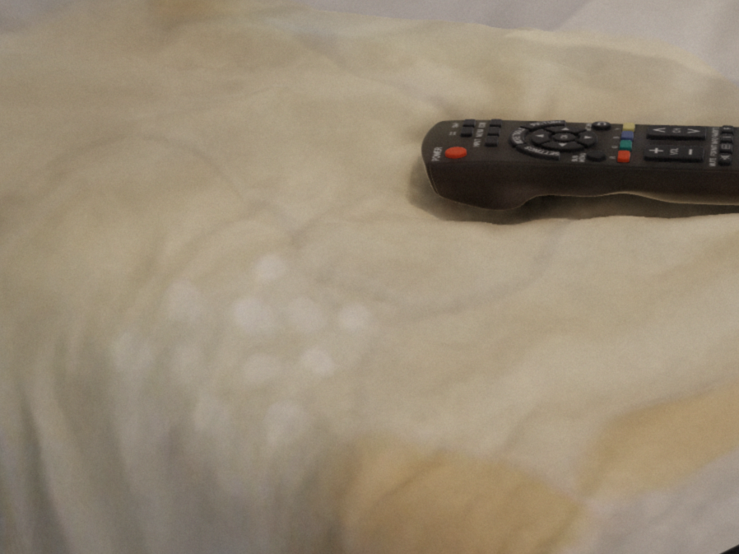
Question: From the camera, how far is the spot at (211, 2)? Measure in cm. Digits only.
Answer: 157

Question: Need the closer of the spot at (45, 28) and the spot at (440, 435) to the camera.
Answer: spot at (440, 435)

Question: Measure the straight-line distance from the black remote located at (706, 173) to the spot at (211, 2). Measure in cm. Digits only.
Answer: 25

